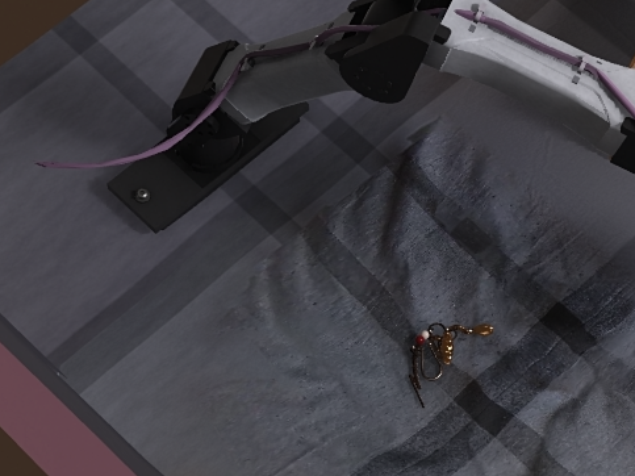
Guess how far the spot at pixel <423, 335> is from the lens.
[A] 387 centimeters
[B] 201 centimeters
[B] 201 centimeters
i need the depth for the spot at pixel <352, 37>
[A] 96 centimeters
[B] 180 centimeters
[B] 180 centimeters
does the spot at pixel <430, 42> exceed 230 centimeters in distance from the camera
[A] No
[B] Yes
[A] No
Next, the distance between the spot at pixel <423, 335> and the spot at pixel <352, 37>.
[A] 126 centimeters
[B] 35 centimeters
[C] 66 centimeters
[D] 239 centimeters
[B] 35 centimeters
